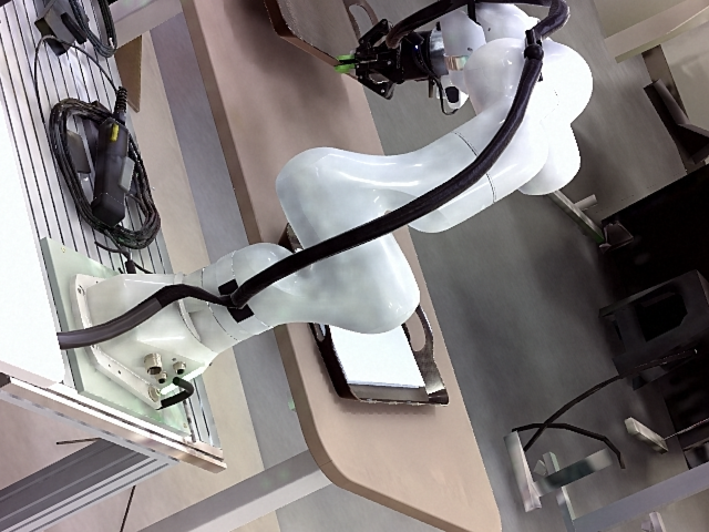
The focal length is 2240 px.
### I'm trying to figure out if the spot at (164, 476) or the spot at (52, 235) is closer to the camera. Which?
Comparing how far the spot at (164, 476) and the spot at (52, 235) are from the camera, the nearer is the spot at (52, 235).

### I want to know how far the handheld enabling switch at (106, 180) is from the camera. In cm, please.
The distance between the lens and the handheld enabling switch at (106, 180) is 309 centimeters.

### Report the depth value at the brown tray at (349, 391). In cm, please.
The brown tray at (349, 391) lies at roughly 318 centimeters from the camera.

